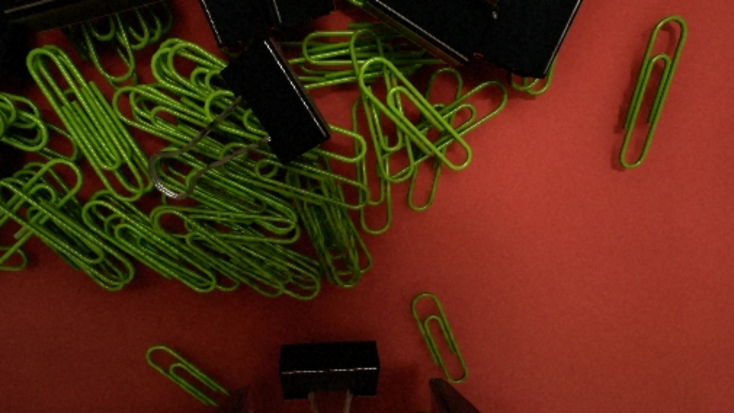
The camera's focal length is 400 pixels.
Question: How far should I advance the hand so its fingertips are level with the black binder clip seen at (x=298, y=364)?
Answer: The along-axis distance from the fingertips to the black binder clip seen at (x=298, y=364) works out to 5 millimetres.

Question: Which one, up or down in the camera frame, makes the tool point straight at pixel (x=64, y=205)?
Answer: From the wrist cam's viewpoint, getting the tool on pixel (x=64, y=205) means going up.

Question: I want to know the distance between the gripper fingertips and pixel (x=374, y=355).
Answer: The distance separating pixel (x=374, y=355) from the fingertips is 15 millimetres.

Question: In the wrist camera's image, what's the vertical gap between the black binder clip seen at (x=298, y=364) and the gripper's pointing direction?
Answer: In the wrist view, the vertical jog that puts the tool tip in line with the black binder clip seen at (x=298, y=364) is 8 millimetres up.

Question: how far in front of the tool tip is pixel (x=64, y=205), along the approach
Answer: The axial distance from the jaws to pixel (x=64, y=205) is 6 millimetres.

Question: The gripper needs to line up with the black binder clip seen at (x=298, y=364); what side-to-side move does that take?
Answer: The off-center distance of the black binder clip seen at (x=298, y=364) from the gripper centerline is 10 millimetres to the left.

Question: what sideways move puts the gripper in line with pixel (x=64, y=205)?
Answer: The horizontal offset in the image from the tool tip to pixel (x=64, y=205) is 57 millimetres to the left.

